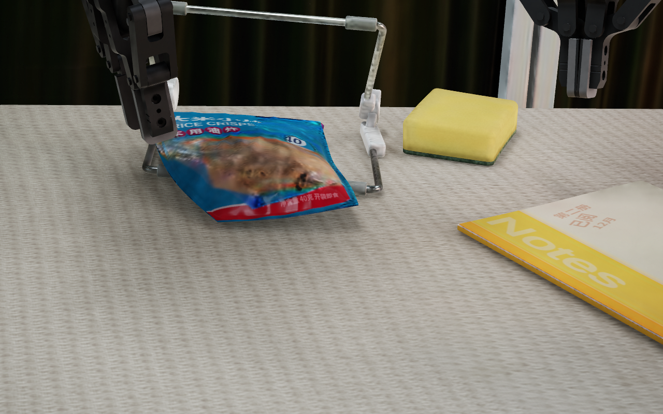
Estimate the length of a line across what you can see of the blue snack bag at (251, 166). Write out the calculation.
Physical span ≈ 11.3 cm
Edges: (165, 166), (336, 166)
Span in the image = 336 - 165 = 171 px
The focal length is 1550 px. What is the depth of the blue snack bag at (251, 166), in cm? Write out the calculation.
Depth = focal length × physical span / span in the image = 1550 × 11.3 / 171 = 102.4 cm
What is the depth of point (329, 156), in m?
1.056
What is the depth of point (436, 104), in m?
1.184
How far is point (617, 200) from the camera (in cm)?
102.1
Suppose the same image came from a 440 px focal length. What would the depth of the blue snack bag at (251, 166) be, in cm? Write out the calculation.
Depth = focal length × physical span / span in the image = 440 × 11.3 / 171 = 29.1 cm
